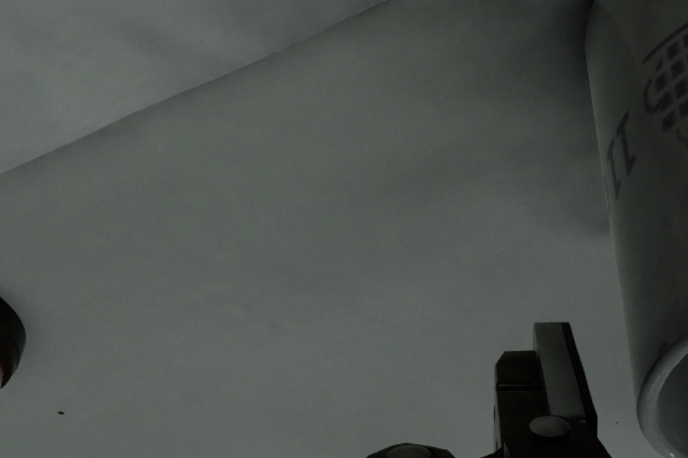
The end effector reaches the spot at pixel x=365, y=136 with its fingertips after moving 5.8cm left, 2.5cm up and 8.8cm forward.
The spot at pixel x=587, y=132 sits 9.2cm from the gripper's fingertips.
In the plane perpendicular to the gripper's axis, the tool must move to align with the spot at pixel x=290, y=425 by 9.8cm left and 10.2cm down.
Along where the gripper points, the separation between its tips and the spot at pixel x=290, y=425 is 17.4cm.
